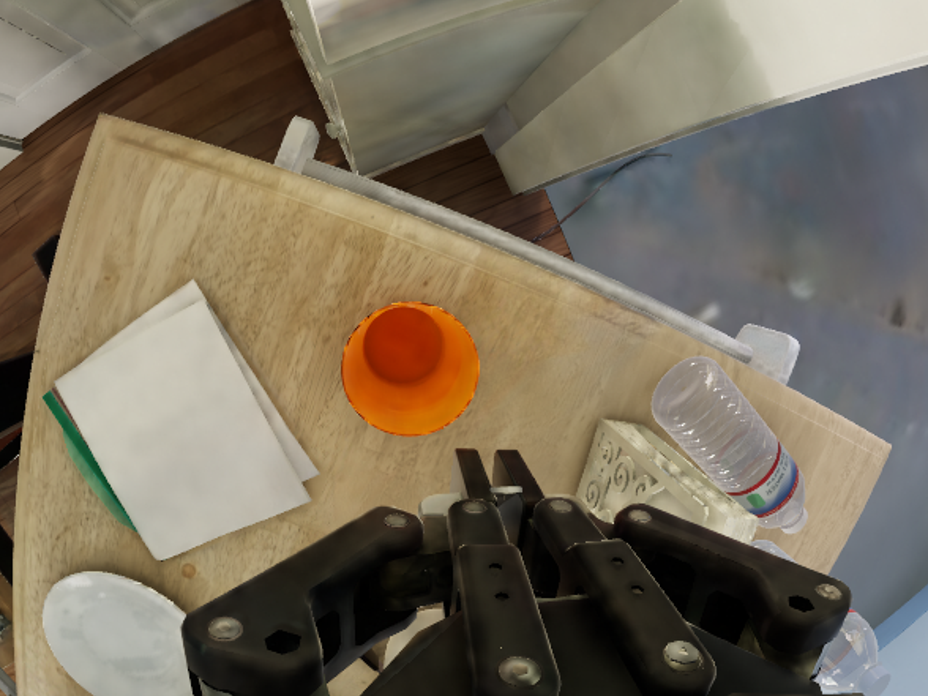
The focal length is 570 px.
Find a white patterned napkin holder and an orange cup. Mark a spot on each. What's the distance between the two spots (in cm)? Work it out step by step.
White patterned napkin holder: pixel (688, 497), depth: about 28.4 cm
Orange cup: pixel (404, 374), depth: about 39.5 cm
Difference in the image plane: about 17.3 cm
Depth difference = 39.5 - 28.4 = 11.1 cm
Straight-line distance = sqrt(difference in the image plane^2 + depth difference^2) = sqrt(17.3^2 + 11.1^2) = 20.6 cm
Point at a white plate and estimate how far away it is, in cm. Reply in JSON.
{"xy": [87, 635], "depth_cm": 42.7}
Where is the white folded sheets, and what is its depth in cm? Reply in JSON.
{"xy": [198, 392], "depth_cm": 38.6}
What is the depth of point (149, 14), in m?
0.948
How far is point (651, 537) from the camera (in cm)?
11.5
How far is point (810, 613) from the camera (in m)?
0.081
